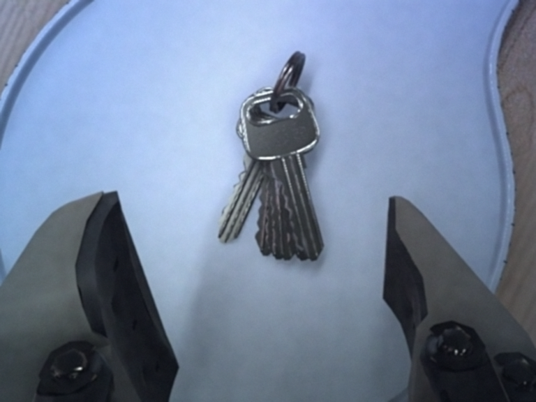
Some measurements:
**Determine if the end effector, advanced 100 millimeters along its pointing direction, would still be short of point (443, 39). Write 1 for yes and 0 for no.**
0

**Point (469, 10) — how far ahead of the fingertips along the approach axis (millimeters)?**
It's 73 millimeters.

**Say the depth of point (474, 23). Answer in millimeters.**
About 176 millimeters from the camera.

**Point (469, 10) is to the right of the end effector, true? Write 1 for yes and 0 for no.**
1

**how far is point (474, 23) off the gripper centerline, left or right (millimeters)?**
It's 74 millimeters right.

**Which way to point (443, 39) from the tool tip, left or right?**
Pretty sure it's right.

